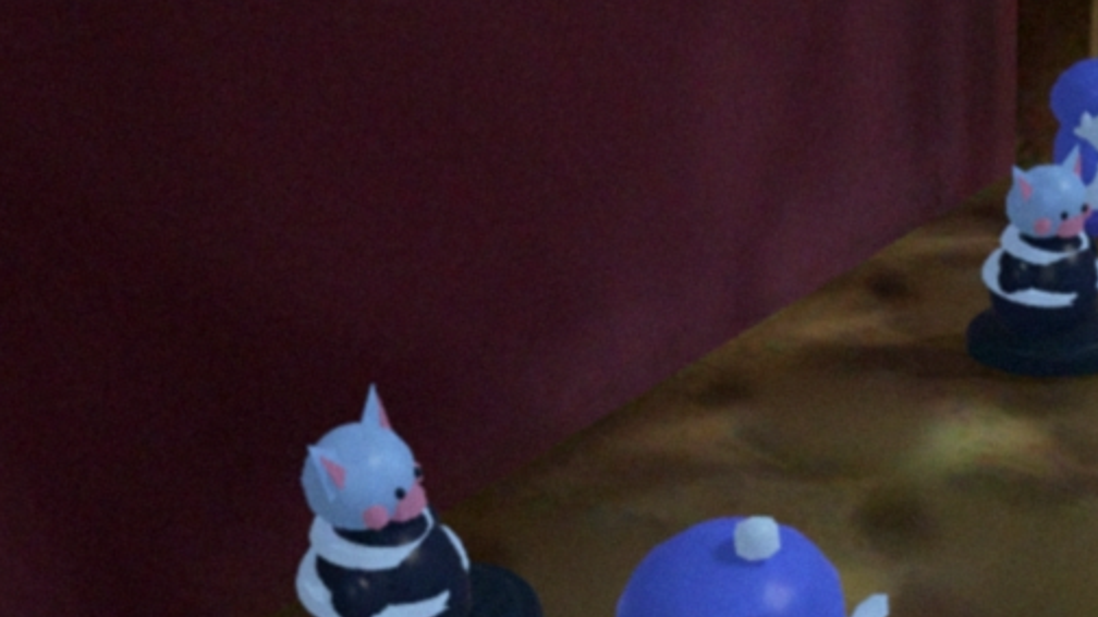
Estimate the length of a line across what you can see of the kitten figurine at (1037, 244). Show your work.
Real size ≈ 4.1 cm
Edge pixels: (1022, 172), (1057, 337)
Size in pixels = √((1057 - 1022)² + (337 - 172)²) = 169 px
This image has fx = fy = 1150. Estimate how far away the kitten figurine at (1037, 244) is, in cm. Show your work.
Depth = focal length · real size / size in pixels = 1150 · 4.1 / 169 = 27.9 cm
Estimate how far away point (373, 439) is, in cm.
18.4
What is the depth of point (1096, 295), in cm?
28.1
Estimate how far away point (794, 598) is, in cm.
12.5
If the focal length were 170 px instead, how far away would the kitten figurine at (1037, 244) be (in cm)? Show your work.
Depth = focal length · real size / size in pixels = 170 · 4.1 / 169 = 4.1 cm
